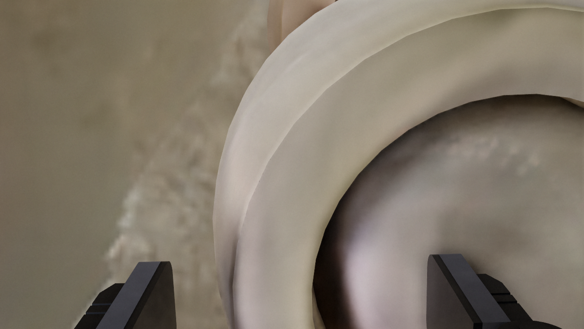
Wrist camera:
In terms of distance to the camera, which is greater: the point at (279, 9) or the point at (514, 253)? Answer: the point at (279, 9)
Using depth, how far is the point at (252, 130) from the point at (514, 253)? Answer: 7.1 centimeters
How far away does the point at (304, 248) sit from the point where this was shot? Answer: 14.0 centimeters
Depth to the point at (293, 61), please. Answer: 16.0 centimeters
